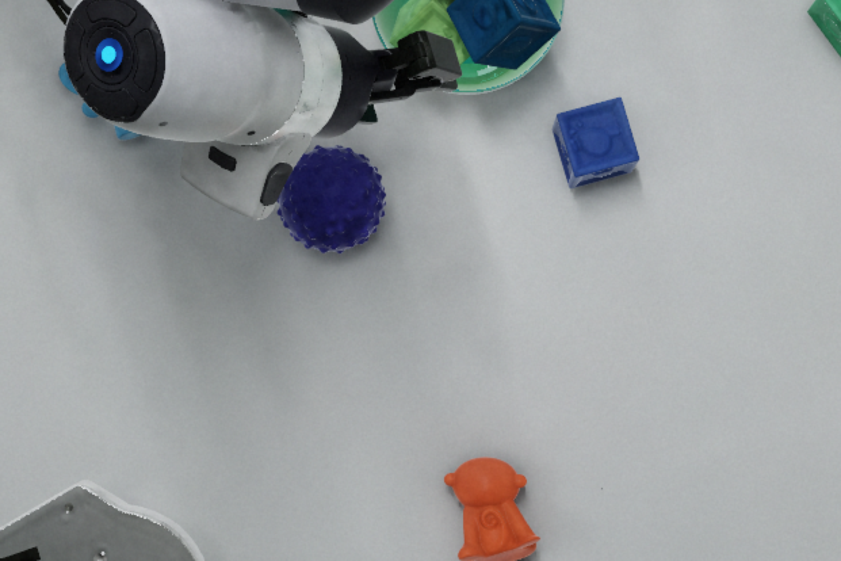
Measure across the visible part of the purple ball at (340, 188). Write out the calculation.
Physical size ≈ 8.5 cm
Edges: (307, 249), (360, 153)
Apparent size = √((360 - 307)² + (249 - 153)²) = 110 px
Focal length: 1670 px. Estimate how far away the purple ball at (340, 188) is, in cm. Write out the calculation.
Distance from the camera = focal length · physical size / apparent size = 1670 · 8.5 / 110 = 129.0 cm
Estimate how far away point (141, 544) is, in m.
1.296
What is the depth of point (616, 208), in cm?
137.2
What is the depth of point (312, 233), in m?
1.290
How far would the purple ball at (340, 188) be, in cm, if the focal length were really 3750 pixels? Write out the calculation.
Distance from the camera = focal length · physical size / apparent size = 3750 · 8.5 / 110 = 289.8 cm
